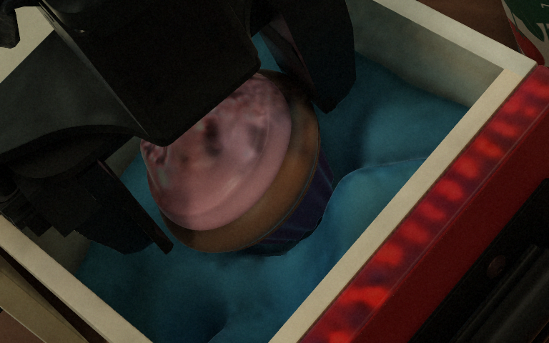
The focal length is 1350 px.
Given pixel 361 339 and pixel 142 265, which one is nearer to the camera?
pixel 361 339

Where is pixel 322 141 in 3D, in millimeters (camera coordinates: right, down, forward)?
(13, -8, 372)

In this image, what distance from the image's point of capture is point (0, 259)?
16.64 inches

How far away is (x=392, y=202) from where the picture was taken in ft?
1.002

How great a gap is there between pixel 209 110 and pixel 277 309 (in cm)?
9.0

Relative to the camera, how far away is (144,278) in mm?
377

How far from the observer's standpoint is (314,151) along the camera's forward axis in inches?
13.29

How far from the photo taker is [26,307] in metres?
0.384

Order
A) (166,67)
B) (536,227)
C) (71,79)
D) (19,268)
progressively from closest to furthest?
(166,67)
(71,79)
(536,227)
(19,268)

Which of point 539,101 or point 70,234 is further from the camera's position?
point 70,234

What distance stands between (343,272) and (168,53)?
69 mm

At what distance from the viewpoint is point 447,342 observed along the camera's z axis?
0.322 m

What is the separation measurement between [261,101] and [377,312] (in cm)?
6.9

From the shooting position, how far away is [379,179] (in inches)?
13.00

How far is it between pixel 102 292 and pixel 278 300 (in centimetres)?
6.2

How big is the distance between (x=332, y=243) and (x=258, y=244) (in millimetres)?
39

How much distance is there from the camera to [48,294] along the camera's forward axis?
43.5 cm

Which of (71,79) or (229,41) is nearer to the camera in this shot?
(229,41)

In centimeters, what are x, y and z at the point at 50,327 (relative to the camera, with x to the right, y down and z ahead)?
(-6.5, 4.6, 39.6)

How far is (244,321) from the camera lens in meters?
0.355

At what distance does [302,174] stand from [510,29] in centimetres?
11.9

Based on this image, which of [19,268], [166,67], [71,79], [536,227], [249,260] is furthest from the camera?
[19,268]

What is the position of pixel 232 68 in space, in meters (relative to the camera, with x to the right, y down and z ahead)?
(-0.009, -0.021, 0.276)
